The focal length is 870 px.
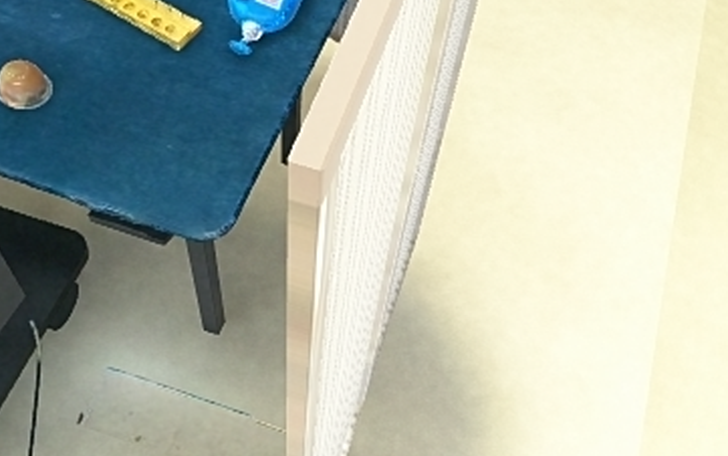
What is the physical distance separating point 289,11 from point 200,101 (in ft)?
0.847

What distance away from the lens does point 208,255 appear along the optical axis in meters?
1.843

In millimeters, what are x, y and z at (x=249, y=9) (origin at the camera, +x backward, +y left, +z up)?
(-1722, 230, 430)

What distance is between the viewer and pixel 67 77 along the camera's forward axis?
5.501ft

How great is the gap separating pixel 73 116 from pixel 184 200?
26.7cm

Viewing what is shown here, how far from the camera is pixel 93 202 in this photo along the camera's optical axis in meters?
1.557

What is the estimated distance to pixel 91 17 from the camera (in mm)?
1750

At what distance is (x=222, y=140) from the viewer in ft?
5.375

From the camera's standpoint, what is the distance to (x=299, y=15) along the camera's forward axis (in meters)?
1.801

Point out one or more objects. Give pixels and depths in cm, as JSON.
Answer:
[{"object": "cup", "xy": [15, 85], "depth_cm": 159.9}, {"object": "blue pump bottle", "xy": [263, 11], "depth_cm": 172.2}]

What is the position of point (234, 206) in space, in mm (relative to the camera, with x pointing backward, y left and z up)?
(-1573, 231, 40)

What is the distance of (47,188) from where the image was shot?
1.569 m

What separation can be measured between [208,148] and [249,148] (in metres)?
0.071

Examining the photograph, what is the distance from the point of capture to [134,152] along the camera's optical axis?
161.1cm

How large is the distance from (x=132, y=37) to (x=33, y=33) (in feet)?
0.573
